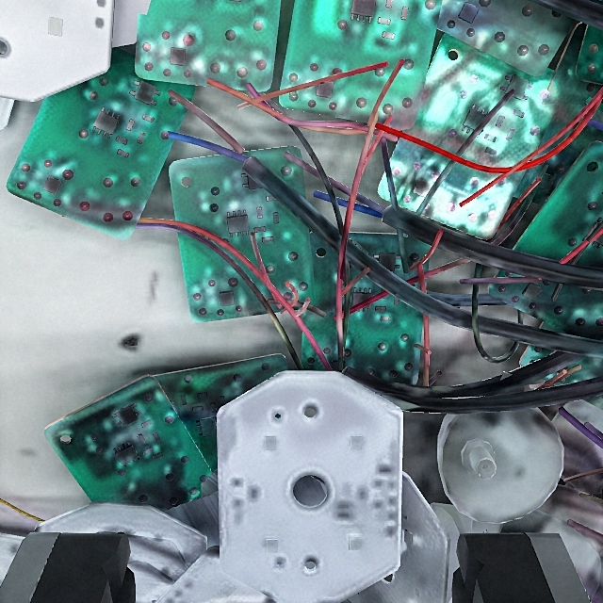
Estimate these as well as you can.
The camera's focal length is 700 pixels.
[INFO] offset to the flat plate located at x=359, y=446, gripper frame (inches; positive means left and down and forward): -0.6, +0.8, +2.2
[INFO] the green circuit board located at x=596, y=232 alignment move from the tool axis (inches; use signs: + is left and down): -2.6, -1.3
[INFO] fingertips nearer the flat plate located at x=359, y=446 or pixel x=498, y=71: flat plate located at x=359, y=446
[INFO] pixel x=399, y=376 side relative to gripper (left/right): right
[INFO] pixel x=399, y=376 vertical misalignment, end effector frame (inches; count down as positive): +0.5
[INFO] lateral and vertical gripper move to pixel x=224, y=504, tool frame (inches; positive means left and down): +0.7, +1.4
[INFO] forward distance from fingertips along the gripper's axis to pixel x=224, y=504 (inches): 2.0
